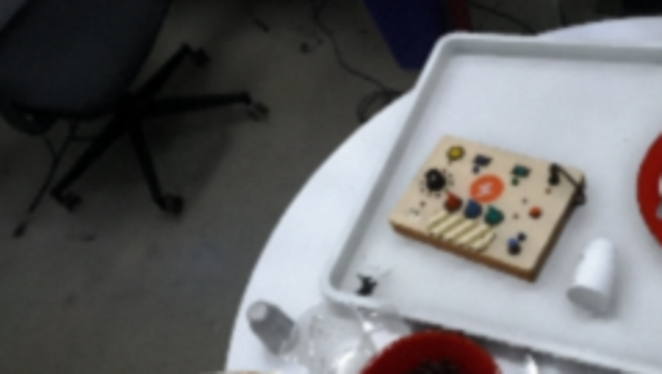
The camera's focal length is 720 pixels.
Operator: The wooden switch board toy at pixel (439, 211) — depth in cm? Spell it out.
Robot: eighty-four centimetres
Operator: 46 centimetres — is the point at (303, 275) closer than that to the camera? (yes/no)
Robot: no
Operator: How far is the desk chair at pixel (56, 73) from me, looking through this camera in cm? Spell it out.
Robot: two hundred one centimetres
Operator: Find which of the point at (627, 15) and the point at (403, 84) lies farther from the camera.
Robot: the point at (403, 84)
Operator: Checking: how far is the point at (463, 48) from my camera right now in cm? Spell it out.
Robot: one hundred four centimetres
